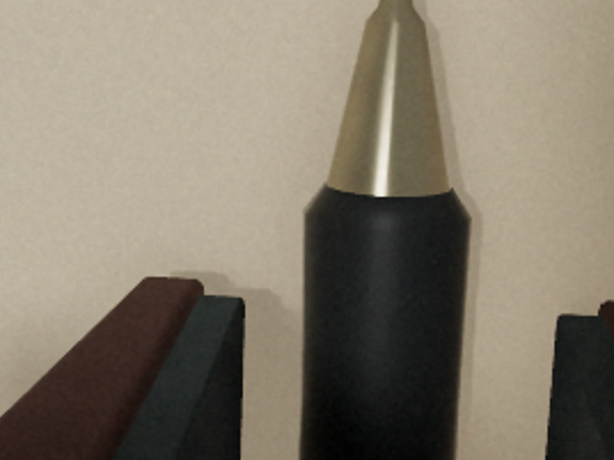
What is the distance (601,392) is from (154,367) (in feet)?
0.084

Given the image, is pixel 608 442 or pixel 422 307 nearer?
pixel 608 442

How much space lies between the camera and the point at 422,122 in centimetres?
10.5

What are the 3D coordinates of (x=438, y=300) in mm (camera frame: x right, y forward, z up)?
(9, 105, -5)

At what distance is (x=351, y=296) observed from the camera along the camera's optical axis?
0.104 metres

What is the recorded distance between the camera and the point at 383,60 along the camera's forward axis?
0.342ft

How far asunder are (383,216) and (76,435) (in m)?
0.033

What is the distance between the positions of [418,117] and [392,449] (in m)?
0.022

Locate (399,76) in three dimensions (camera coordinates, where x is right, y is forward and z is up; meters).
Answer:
(0.006, 0.104, 0.010)

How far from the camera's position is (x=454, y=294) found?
10.6 centimetres

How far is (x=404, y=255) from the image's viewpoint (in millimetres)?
103

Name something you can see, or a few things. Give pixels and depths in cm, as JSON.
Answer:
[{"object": "pen", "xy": [395, 349], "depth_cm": 10.5}]

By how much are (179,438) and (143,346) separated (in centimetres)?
1.4

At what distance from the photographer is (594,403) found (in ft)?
0.287

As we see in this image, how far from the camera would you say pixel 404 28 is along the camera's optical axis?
0.104m

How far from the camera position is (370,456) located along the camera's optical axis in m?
0.106
